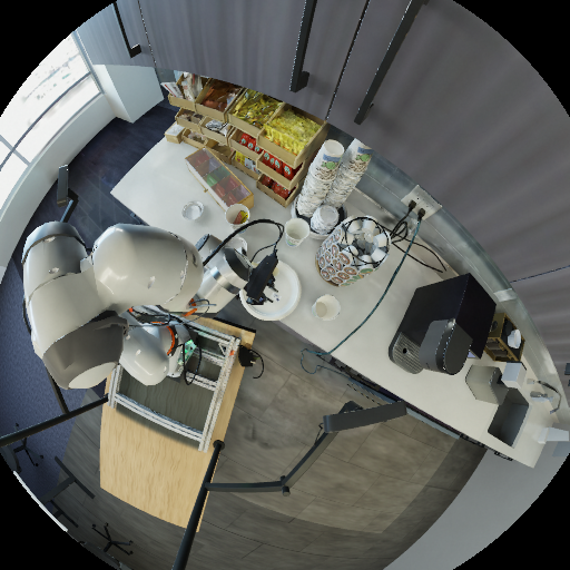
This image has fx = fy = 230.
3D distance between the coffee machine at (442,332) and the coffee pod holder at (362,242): 407 mm
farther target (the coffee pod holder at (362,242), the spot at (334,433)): The coffee pod holder at (362,242)
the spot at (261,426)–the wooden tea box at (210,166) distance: 1737 mm
